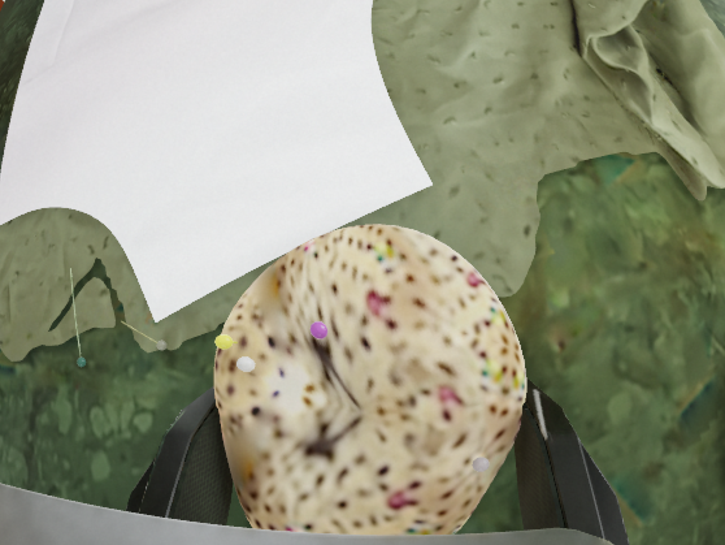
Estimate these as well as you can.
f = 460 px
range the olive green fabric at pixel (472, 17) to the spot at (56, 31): 237 millimetres
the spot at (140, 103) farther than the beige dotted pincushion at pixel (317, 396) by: 87 millimetres
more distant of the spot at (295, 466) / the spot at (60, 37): the spot at (60, 37)
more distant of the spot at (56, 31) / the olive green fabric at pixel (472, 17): the spot at (56, 31)
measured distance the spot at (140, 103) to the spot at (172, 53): 29 millimetres
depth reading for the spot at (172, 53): 195 millimetres
